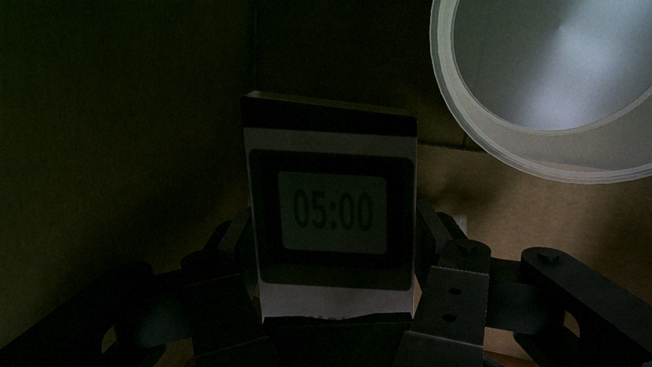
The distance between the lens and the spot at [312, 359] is 75 mm.
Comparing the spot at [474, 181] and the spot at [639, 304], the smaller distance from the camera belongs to the spot at [639, 304].
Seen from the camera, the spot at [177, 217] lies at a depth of 150 mm.
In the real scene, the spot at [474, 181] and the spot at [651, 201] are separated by 61 mm, point to point.
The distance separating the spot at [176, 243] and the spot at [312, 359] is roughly 93 mm.
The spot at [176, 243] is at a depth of 152 mm.
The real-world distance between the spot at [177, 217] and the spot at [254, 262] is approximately 34 mm.
